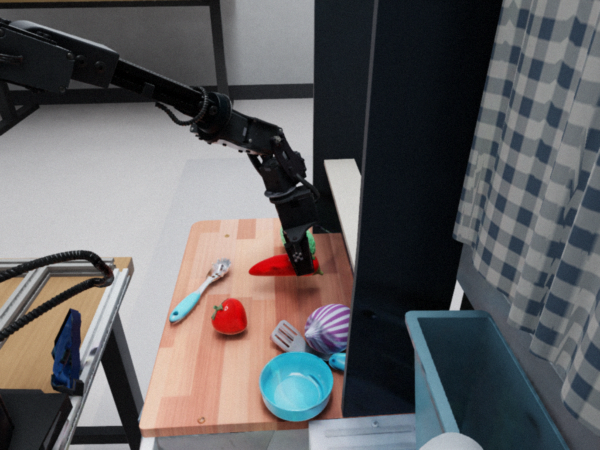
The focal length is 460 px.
How far away from the viewer does the blue bowl @ [296, 396] sit? -> About 46.6 centimeters from the camera.
How far is the pasta spoon @ [217, 272] from me, looking through this camera? -> Somewhere near 64.3 centimeters.
Which of these is closer to the viewer: the red strawberry @ [224, 318] or pixel [84, 416]? -> The red strawberry @ [224, 318] is nearer.
From the camera's point of view, is pixel [527, 171] or pixel [223, 186] farther away? -> The more distant is pixel [223, 186].
Pixel [437, 228] nearer to the lens than pixel [572, 45]? Reply YES or NO. -> NO
